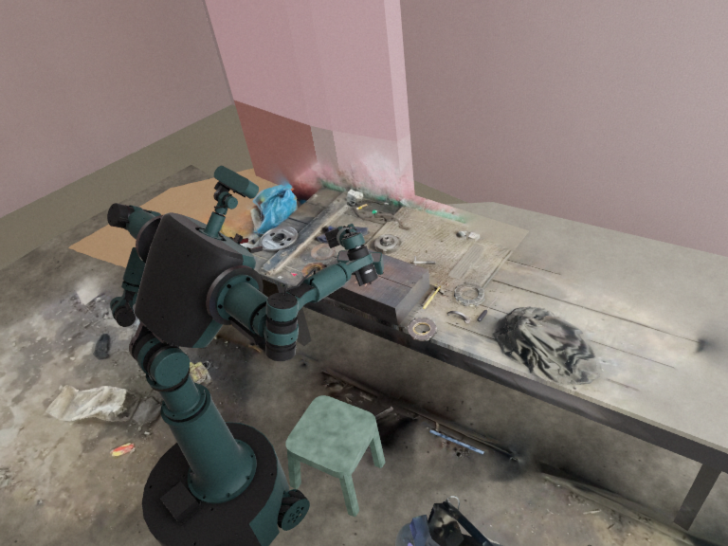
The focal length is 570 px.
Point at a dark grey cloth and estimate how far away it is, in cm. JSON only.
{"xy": [535, 349], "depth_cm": 187.5}
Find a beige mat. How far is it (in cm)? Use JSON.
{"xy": [434, 220], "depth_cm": 250.1}
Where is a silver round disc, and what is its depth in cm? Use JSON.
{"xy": [270, 245], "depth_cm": 249.9}
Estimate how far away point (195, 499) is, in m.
2.01
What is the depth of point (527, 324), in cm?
188.7
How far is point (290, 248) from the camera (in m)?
2.46
